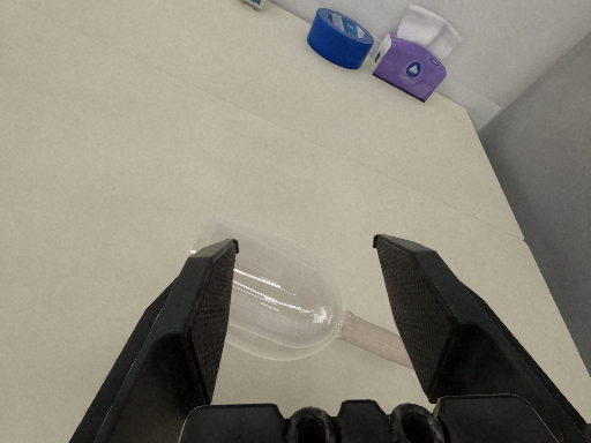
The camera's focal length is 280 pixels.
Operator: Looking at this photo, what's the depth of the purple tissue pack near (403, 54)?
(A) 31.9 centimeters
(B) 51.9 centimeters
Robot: (B) 51.9 centimeters
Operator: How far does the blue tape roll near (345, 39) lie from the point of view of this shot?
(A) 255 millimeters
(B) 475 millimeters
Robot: (B) 475 millimeters
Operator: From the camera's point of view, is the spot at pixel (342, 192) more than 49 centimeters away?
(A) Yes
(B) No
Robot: (B) No
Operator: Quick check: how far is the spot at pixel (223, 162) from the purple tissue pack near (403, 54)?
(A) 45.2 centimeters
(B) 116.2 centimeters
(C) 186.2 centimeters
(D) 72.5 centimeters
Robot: (A) 45.2 centimeters
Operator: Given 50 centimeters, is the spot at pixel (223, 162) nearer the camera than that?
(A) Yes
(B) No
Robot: (A) Yes
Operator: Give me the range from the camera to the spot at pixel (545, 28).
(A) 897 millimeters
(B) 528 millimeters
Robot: (B) 528 millimeters
